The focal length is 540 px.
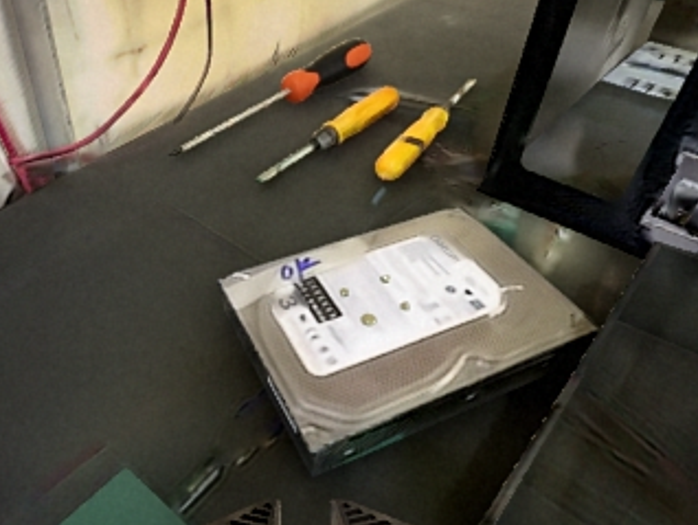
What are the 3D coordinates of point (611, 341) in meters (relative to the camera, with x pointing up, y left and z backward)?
(-0.038, -0.116, -0.258)

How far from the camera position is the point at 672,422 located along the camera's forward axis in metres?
0.227

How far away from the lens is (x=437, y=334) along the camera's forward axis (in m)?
0.231

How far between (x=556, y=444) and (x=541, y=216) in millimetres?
166

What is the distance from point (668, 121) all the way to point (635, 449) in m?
0.162

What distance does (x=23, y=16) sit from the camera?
0.287 metres

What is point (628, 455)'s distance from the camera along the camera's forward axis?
0.213m

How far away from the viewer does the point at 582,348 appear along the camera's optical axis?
0.813ft

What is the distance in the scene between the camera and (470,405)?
22.8 cm

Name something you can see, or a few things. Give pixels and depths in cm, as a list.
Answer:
- silver hard drive (380, 400): 20.2 cm
- black-orange screwdriver (347, 53): 46.0 cm
- yellow screwdriver (376, 104): 41.1 cm

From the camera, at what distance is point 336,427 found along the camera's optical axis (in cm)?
19.1

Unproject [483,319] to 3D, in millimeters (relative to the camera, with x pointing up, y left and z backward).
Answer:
(-27, -56, -241)

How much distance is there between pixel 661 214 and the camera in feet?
1.025

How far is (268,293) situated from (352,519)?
5.31 inches

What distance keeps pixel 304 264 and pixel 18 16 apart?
21.1 cm
